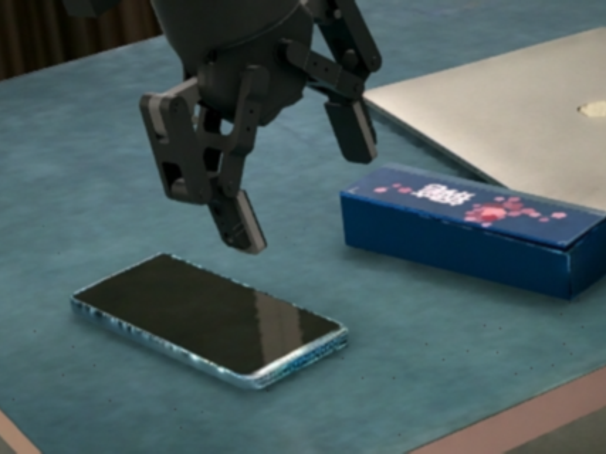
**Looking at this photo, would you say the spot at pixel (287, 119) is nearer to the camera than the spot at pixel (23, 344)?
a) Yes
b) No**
b

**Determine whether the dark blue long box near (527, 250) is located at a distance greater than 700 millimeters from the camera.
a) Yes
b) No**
a

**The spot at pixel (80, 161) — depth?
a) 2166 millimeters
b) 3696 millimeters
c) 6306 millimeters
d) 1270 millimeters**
d

